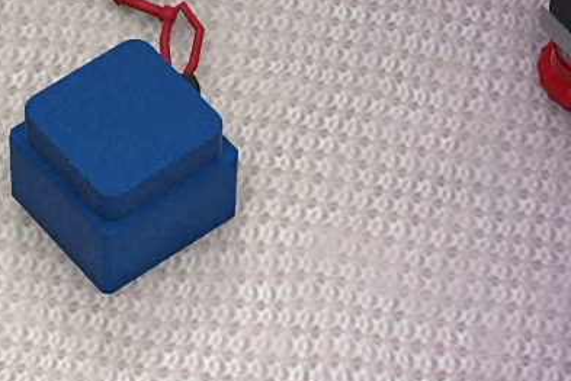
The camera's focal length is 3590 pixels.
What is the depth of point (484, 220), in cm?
130.1
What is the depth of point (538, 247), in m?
1.294
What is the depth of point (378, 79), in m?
1.339
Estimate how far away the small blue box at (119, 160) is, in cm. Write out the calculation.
Actual size ≈ 7.6 cm
Endpoints: (65, 75), (177, 252)
Apparent size = √((177 - 65)² + (252 - 75)²) = 209 px
Depth = focal length · actual size / apparent size = 3590 · 7.6 / 209 = 130.5 cm
